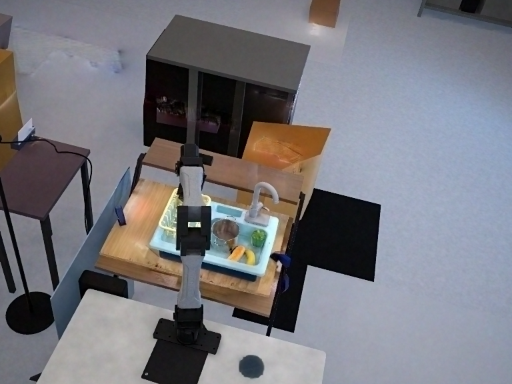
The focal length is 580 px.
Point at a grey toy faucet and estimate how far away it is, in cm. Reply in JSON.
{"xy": [261, 219], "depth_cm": 197.4}
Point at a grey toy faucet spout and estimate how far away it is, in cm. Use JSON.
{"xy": [253, 206], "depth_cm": 194.0}
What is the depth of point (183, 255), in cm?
154.0
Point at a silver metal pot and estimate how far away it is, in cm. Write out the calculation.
Location: (228, 235)
Endpoints: (224, 251), (226, 216)
Size in pixels = sqrt((226 - 224)^2 + (251 - 216)^2) = 35 px
Physical size: about 12.3 cm
Distance from the camera = focal length * physical size / size in pixels = 580 * 12.3 / 35 = 203.8 cm
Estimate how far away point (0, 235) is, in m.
2.33
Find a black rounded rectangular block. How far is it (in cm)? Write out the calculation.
Location: (115, 283)
Endpoints: (78, 285), (127, 283)
Size in pixels = sqrt((127 - 78)^2 + (285 - 283)^2) = 49 px
Physical size: about 15.5 cm
Distance from the camera = focal length * physical size / size in pixels = 580 * 15.5 / 49 = 183.5 cm
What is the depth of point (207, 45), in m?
2.98
